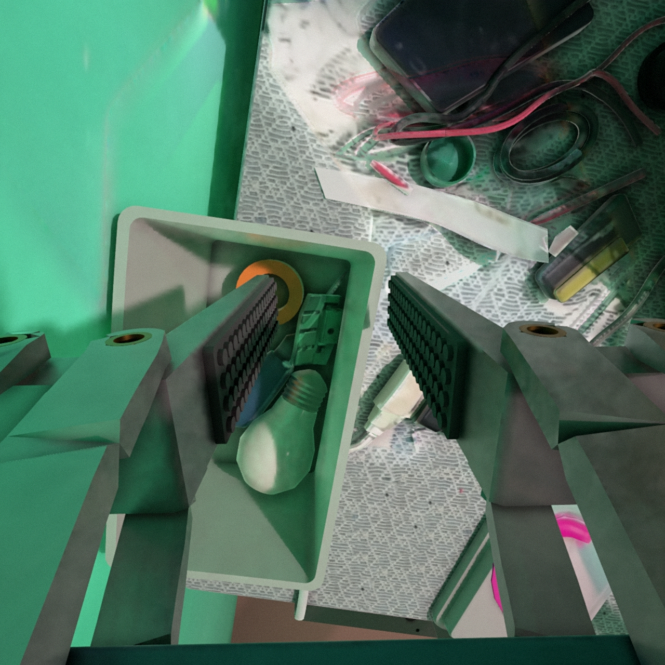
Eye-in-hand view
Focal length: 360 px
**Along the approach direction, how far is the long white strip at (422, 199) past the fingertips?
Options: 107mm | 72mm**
107mm

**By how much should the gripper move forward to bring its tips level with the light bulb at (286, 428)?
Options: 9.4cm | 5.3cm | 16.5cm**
5.3cm

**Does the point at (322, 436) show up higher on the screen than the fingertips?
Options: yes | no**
no

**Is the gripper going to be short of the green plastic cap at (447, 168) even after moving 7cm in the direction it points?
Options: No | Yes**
Yes

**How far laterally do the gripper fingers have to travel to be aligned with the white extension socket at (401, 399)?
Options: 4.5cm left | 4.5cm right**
4.5cm right

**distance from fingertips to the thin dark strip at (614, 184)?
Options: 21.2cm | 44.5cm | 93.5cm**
21.2cm

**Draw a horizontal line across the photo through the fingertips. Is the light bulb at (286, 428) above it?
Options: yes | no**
no

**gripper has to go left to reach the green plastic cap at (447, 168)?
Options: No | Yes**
No

